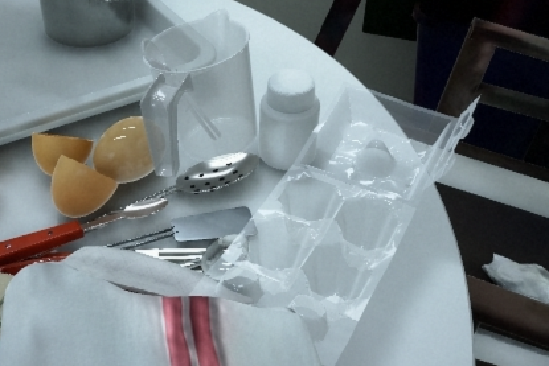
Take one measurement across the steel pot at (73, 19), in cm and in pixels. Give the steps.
Physical size ≈ 8.7 cm
Opposite edges: (39, 3), (133, 0)
Size in the image = √((133 − 39)² + (3 − 0)²) = 94 px
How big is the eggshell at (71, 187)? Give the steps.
Physical size ≈ 4.0 cm
Opposite edges: (51, 178), (104, 204)
Size in the image = √((104 − 51)² + (204 − 178)²) = 59 px
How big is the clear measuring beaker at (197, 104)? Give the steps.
Physical size ≈ 10.9 cm
Opposite edges: (190, 21), (202, 160)
Size in the image = √((202 − 190)² + (160 − 21)²) = 140 px
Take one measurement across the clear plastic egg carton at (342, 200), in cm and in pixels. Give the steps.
Physical size ≈ 9.2 cm
Opposite edges: (289, 169), (402, 236)
Size in the image = √((402 − 289)² + (236 − 169)²) = 131 px
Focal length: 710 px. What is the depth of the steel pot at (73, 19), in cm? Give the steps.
Distance from the camera = focal length × physical size / size in the image = 710 × 8.7 / 94 = 65.7 cm
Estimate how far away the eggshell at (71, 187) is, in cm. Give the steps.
Distance from the camera = focal length × physical size / size in the image = 710 × 4.0 / 59 = 48.1 cm
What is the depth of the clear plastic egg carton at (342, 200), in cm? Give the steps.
Distance from the camera = focal length × physical size / size in the image = 710 × 9.2 / 131 = 49.9 cm
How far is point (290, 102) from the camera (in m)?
0.516
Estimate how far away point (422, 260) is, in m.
0.482
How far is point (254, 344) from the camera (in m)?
0.347
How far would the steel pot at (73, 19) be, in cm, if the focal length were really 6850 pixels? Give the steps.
Distance from the camera = focal length × physical size / size in the image = 6850 × 8.7 / 94 = 634.0 cm
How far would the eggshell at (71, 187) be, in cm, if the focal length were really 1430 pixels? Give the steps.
Distance from the camera = focal length × physical size / size in the image = 1430 × 4.0 / 59 = 96.9 cm
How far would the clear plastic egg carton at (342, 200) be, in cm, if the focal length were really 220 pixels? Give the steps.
Distance from the camera = focal length × physical size / size in the image = 220 × 9.2 / 131 = 15.5 cm
